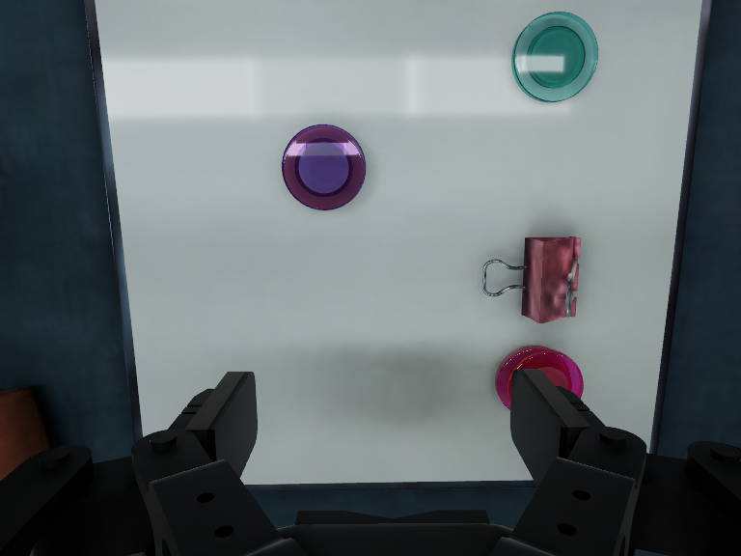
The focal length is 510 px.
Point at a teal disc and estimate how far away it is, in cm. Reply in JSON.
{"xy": [540, 68], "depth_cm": 18.4}
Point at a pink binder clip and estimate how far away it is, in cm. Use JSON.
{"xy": [548, 278], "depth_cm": 19.5}
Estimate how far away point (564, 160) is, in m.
0.199
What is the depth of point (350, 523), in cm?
8.2
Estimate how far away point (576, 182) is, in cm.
20.0
